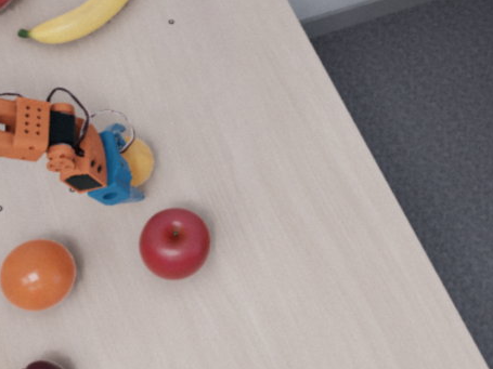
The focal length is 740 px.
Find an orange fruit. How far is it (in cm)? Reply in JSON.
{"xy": [27, 266], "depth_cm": 72.9}
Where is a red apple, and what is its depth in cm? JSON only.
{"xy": [164, 250], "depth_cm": 76.2}
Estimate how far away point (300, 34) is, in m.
1.02
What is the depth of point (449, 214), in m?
1.74
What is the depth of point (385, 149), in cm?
179.7
